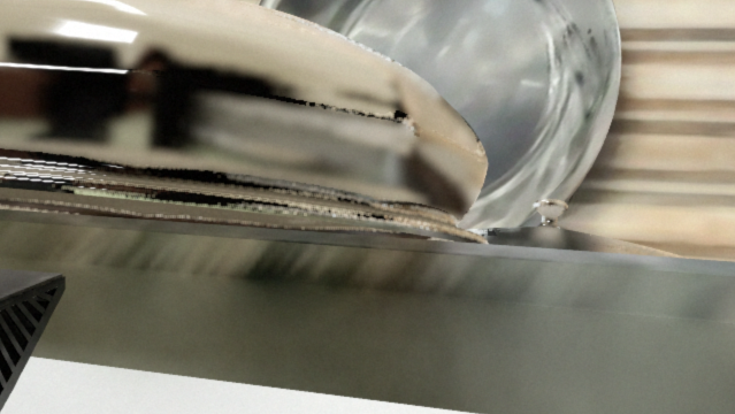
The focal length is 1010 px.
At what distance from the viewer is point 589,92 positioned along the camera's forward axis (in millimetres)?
671

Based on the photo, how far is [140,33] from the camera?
0.607ft

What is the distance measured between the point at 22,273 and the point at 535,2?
573mm

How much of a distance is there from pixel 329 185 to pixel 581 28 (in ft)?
1.698

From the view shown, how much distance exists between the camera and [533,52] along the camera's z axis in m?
0.706

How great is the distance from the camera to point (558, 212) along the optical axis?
51.6cm

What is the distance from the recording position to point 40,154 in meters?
0.183

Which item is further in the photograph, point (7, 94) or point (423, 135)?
point (423, 135)

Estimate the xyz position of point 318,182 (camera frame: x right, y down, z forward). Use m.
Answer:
(-0.010, -0.005, 0.199)

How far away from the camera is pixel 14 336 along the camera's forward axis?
174 mm

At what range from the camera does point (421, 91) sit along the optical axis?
226mm

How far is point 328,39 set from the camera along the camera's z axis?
0.212 meters

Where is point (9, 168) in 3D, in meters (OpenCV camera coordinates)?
(-0.063, -0.007, 0.179)

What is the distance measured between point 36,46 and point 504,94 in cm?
55.2

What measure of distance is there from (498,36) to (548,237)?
11.40 inches

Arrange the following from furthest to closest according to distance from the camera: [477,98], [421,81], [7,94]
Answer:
[477,98], [421,81], [7,94]

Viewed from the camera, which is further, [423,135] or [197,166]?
[423,135]

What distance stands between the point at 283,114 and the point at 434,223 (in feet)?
0.142

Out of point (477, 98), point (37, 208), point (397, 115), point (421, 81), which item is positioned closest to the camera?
point (397, 115)

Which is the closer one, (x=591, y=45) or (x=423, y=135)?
(x=423, y=135)

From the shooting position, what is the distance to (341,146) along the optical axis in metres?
0.199

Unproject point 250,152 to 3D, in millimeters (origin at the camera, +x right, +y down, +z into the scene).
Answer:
(-22, -10, 190)

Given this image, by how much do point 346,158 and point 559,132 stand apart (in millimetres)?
506
